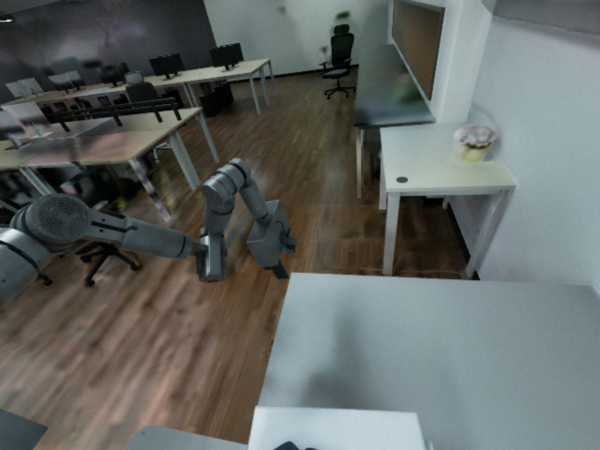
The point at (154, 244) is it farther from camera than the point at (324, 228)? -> No
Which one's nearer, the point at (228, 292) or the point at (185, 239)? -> point at (185, 239)
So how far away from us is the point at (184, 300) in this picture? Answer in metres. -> 2.02
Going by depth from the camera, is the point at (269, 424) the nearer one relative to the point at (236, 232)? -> Yes
